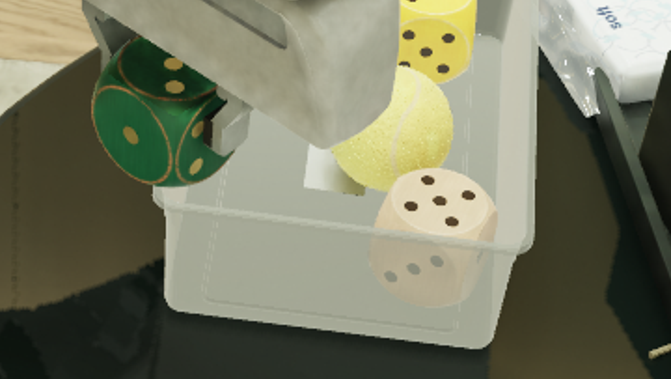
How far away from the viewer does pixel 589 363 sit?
108.3 centimetres

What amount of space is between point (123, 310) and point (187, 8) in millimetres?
232

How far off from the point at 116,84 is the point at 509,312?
0.871 ft

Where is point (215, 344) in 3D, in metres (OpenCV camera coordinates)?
(-0.057, 0.074, 1.067)

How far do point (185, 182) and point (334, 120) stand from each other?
111mm

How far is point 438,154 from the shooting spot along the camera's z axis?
3.694ft

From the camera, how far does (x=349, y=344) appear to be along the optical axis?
1076mm

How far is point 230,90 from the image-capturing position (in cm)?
89.8

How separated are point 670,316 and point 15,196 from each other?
0.332 m

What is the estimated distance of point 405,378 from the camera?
1064mm

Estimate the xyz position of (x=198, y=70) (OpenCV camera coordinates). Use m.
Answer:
(-0.055, -0.048, 0.906)

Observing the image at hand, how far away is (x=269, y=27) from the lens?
2.839 feet

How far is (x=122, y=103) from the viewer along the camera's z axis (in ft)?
3.075

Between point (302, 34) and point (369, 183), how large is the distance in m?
0.299

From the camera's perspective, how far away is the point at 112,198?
1.134 m

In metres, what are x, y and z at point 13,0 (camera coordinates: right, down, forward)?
(-0.275, -0.161, 1.915)

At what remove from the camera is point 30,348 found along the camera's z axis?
1054 millimetres
